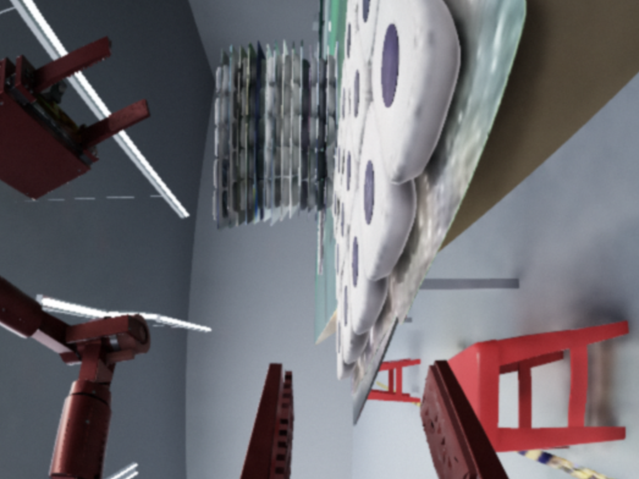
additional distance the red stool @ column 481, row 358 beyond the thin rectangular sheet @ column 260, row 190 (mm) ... 323
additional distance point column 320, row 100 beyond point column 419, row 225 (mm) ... 382
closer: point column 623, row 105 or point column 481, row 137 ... point column 481, row 137
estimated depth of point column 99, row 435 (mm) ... 422
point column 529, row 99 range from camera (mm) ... 65
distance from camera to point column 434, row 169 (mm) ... 75
